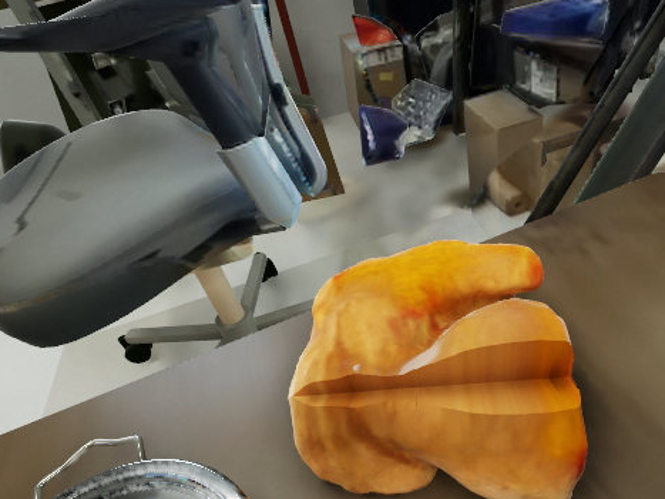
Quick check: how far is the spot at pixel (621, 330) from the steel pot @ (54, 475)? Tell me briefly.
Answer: 22.7 cm
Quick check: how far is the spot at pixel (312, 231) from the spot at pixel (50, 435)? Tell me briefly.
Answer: 140.7 cm
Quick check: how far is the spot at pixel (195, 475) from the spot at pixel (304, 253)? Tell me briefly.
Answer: 139.4 cm
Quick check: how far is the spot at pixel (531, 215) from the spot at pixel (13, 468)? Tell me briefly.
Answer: 28.0 cm
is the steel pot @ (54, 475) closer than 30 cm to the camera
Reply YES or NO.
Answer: YES.
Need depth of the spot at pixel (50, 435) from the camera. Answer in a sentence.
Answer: The camera is 23.1 cm from the spot at pixel (50, 435).
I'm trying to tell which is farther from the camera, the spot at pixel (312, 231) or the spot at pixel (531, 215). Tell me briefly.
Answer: Looks like the spot at pixel (312, 231).
